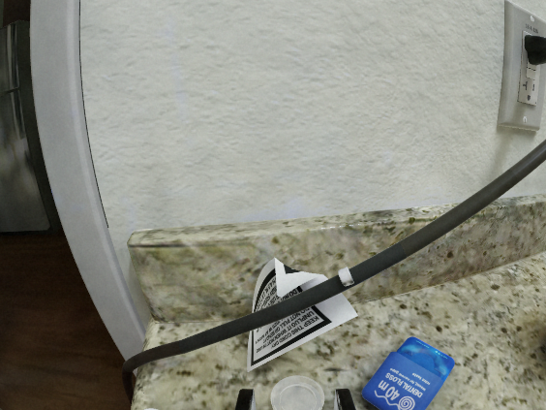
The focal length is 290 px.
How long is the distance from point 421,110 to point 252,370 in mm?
215

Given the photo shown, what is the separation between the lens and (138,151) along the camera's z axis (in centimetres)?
17.3

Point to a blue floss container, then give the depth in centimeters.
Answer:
(404, 398), 12.9 centimeters

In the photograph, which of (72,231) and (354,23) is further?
(72,231)

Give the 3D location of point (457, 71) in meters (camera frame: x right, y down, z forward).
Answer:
(0.136, -0.100, 0.172)

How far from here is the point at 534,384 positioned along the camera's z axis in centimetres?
12.1

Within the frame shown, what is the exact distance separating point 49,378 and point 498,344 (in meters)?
1.465

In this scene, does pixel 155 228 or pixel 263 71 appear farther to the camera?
pixel 155 228

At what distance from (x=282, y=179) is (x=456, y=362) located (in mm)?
182

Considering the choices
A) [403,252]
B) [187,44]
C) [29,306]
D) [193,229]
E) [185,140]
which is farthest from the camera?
[29,306]

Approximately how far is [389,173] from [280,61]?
11.0 cm

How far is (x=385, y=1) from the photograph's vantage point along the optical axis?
149mm

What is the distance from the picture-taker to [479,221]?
0.212m

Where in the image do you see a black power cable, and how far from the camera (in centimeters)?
[248,323], 13.4 centimeters

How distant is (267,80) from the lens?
165 mm

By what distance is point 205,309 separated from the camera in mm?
210

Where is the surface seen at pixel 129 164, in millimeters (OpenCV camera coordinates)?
(-94, -26, 175)

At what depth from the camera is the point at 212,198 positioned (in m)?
0.193

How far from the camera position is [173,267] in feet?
0.626
